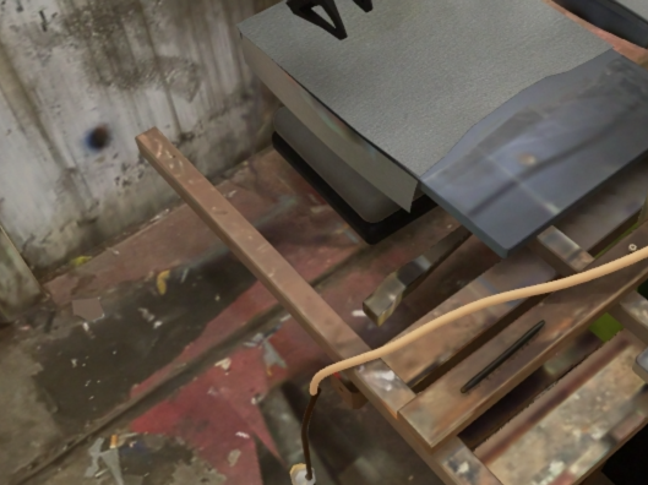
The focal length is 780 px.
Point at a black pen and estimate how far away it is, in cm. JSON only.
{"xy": [496, 365], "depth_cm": 85.9}
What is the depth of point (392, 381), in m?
0.894
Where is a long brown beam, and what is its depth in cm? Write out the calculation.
Pixel: (588, 301)
Edge pixels: (548, 295), (579, 334)
Size in pixels = sqrt((579 - 548)**2 + (334 - 295)**2) = 50 px
True size ~ 5.8 cm
Depth = focal length * true size / size in pixels = 780 * 5.8 / 50 = 90.5 cm
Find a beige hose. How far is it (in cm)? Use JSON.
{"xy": [644, 251], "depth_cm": 90.6}
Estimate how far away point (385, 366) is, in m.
0.905
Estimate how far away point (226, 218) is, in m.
1.038
